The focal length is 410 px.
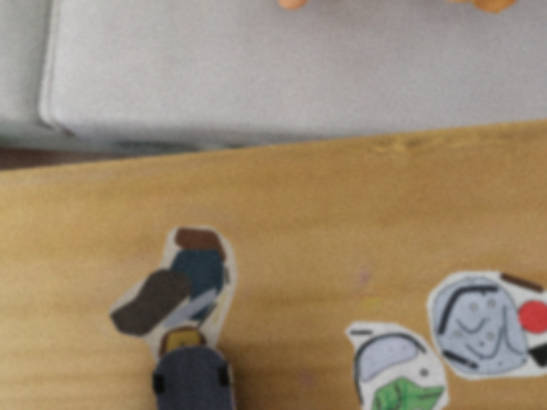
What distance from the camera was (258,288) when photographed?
186mm

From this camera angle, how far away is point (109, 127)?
763mm

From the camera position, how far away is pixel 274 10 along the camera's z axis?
76.7 cm

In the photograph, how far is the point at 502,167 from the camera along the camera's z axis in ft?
0.665

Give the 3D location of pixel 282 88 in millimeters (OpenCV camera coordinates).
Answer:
(-1, -204, 750)

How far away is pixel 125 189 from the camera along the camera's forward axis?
0.188 metres

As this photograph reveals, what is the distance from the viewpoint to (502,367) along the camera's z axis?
7.46 inches

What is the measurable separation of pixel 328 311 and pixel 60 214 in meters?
0.134

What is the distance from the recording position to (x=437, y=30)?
2.576 ft

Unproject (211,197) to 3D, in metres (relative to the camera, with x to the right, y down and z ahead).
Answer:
(-0.033, -0.003, 0.190)

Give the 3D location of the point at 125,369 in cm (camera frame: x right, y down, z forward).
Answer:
(-7.1, 7.7, 17.6)

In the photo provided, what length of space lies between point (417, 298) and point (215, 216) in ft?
0.319

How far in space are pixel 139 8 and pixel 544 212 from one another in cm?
76.6

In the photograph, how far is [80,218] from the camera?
0.184 metres

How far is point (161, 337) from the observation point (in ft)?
0.588
